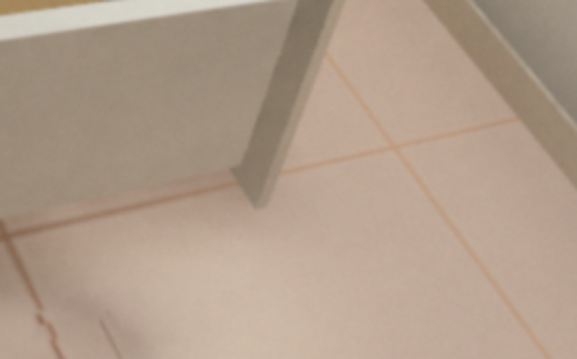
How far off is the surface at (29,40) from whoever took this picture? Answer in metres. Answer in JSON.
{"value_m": 0.68}
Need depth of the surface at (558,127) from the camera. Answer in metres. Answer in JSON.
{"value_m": 1.83}
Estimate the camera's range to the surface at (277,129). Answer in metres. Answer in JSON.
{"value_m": 1.56}
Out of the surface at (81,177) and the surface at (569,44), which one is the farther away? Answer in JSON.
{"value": "surface at (569,44)"}
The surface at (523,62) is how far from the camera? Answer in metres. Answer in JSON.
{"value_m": 1.88}
